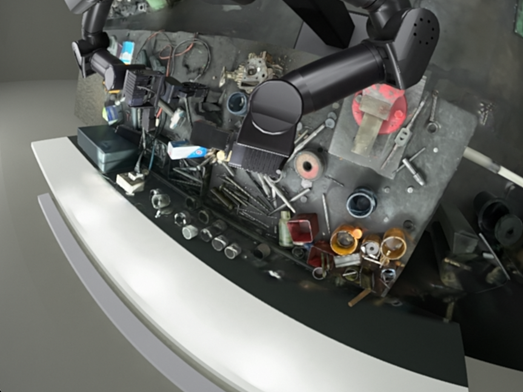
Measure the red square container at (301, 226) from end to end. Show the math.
Physical span: about 10.1 cm
Endpoints: (288, 228), (318, 227)
Span in pixels = sqrt((318 - 288)^2 + (228 - 227)^2) = 30 px
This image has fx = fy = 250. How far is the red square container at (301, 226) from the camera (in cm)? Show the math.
Distance from the camera = focal length * physical span / span in pixels = 250 * 10.1 / 30 = 84.2 cm
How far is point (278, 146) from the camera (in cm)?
33.7
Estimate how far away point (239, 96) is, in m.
0.767
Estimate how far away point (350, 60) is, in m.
0.341
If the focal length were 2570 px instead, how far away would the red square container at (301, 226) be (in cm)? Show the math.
Distance from the camera = focal length * physical span / span in pixels = 2570 * 10.1 / 30 = 865.2 cm
